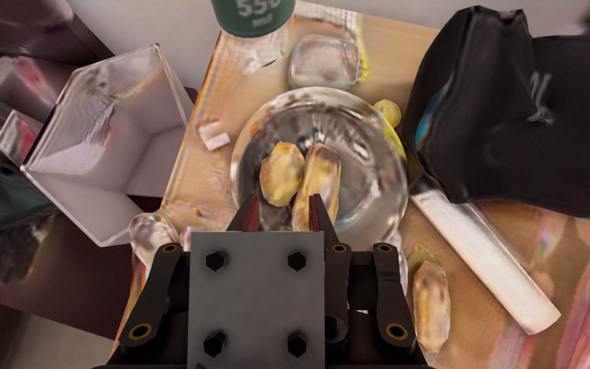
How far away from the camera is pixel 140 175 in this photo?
0.482 metres

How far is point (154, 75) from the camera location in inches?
14.66

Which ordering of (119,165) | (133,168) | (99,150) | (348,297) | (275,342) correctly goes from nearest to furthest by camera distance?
(275,342)
(348,297)
(99,150)
(119,165)
(133,168)

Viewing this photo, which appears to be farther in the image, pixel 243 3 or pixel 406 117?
pixel 406 117

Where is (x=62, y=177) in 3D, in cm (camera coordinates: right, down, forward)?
(-28.4, -0.9, 36.4)

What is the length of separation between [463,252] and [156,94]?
0.407 m

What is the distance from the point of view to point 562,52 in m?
0.212

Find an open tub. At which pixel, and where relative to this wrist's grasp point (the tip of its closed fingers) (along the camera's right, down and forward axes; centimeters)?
(134,127), offset (-23.2, -10.2, 24.0)

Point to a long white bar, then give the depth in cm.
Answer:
[497,262], 24.0 cm

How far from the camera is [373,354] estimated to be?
0.084 meters

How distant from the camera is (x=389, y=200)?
25.2 centimetres

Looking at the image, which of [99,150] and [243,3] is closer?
[243,3]

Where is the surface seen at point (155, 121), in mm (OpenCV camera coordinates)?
(-216, -98, 461)

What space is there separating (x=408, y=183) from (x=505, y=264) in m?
0.100

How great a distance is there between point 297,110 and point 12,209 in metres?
0.418

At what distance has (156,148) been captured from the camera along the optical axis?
490 millimetres

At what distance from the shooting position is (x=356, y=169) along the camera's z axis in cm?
26.7

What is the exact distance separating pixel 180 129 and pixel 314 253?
48.8 cm

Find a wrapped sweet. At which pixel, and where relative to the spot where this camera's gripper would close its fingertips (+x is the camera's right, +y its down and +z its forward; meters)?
[426,298], offset (0.113, 0.074, 0.032)

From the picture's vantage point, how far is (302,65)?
0.270 meters
